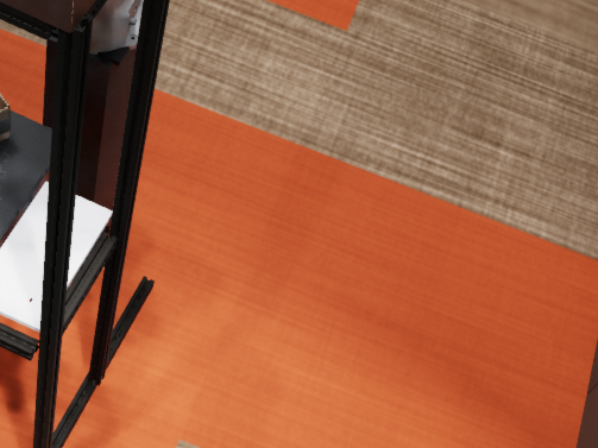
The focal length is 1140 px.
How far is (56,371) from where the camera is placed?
208.9 cm

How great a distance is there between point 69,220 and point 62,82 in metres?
0.325

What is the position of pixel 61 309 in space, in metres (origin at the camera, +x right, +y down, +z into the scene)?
(-0.405, 0.145, 1.913)

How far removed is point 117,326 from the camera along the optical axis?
2792mm

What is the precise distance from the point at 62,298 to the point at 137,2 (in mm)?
725

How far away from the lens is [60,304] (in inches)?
73.43

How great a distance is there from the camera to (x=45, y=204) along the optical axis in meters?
2.146

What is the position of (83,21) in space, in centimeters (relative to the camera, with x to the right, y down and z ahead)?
(-25.6, -23.9, 136.1)

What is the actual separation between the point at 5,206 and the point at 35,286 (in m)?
0.186

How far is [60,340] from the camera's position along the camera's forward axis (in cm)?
199.3

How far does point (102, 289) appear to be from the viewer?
7.673ft

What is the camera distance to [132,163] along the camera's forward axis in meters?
1.983

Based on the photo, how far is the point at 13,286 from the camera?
2030mm

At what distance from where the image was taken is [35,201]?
7.037 ft

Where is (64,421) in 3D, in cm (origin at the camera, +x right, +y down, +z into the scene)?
(-54.9, 46.2, 261.7)

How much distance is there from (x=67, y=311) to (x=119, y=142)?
27.03 inches
